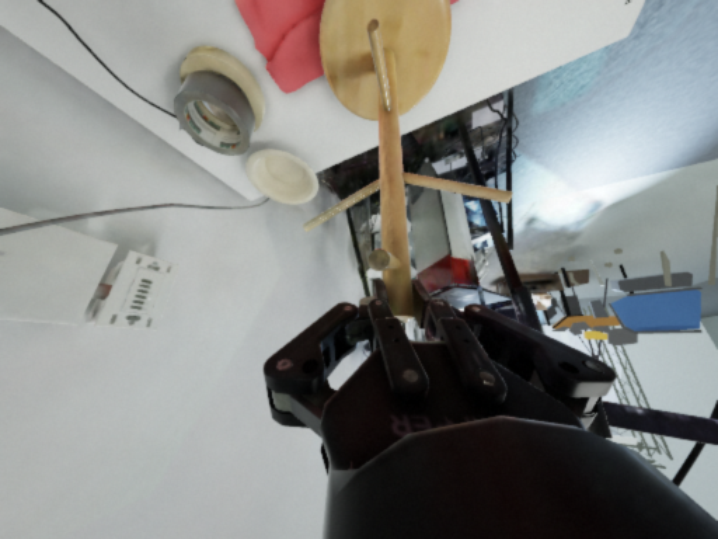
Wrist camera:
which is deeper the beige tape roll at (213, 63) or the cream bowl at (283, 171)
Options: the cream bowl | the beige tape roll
the cream bowl
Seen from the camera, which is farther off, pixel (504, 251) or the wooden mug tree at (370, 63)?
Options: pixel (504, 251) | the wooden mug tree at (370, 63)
pixel (504, 251)
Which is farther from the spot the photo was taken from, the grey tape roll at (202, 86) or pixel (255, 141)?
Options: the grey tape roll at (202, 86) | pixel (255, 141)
pixel (255, 141)
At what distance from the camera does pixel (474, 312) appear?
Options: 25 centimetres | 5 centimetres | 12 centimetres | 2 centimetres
12 centimetres
